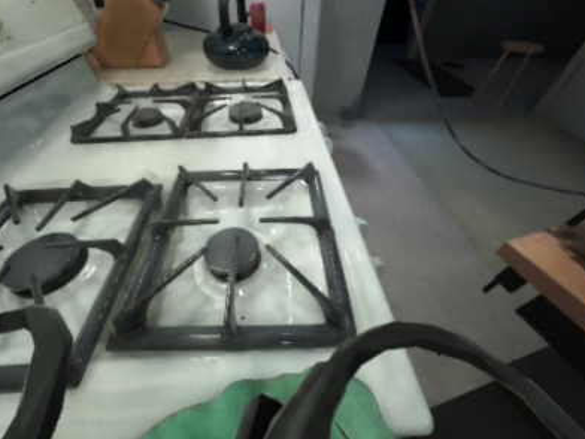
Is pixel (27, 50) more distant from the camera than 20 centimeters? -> Yes
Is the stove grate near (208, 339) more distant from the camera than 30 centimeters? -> No
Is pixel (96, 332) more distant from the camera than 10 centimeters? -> Yes
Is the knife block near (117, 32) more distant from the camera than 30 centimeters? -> Yes
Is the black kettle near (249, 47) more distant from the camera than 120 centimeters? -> No
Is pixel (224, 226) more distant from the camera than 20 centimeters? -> Yes
